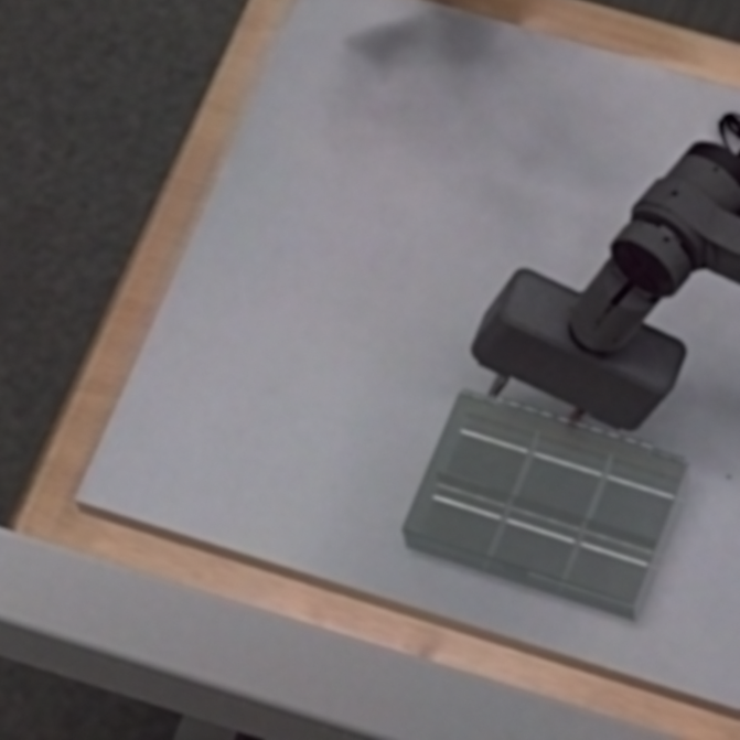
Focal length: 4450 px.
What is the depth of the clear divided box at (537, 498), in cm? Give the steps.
Real size ≈ 18.5 cm
Endpoints: (428, 463), (669, 541)
Apparent size = √((669 − 428)² + (541 − 463)²) = 253 px
Depth = focal length × real size ÷ apparent size = 4450 × 18.5 ÷ 253 = 325.4 cm
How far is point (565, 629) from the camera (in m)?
3.254
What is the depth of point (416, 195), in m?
3.450
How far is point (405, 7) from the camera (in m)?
3.536
